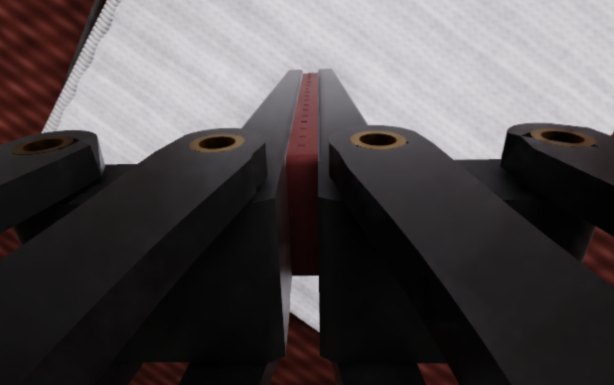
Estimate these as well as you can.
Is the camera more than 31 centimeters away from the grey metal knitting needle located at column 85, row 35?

no

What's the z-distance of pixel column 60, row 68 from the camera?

It's about 14.8 centimeters away.

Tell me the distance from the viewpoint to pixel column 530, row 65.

Around 12.4 centimeters.

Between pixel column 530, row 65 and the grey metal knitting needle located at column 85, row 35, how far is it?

About 15.9 centimeters apart.

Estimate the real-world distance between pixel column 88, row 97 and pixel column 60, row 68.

Just about 2.0 centimeters.

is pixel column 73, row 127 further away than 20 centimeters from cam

no

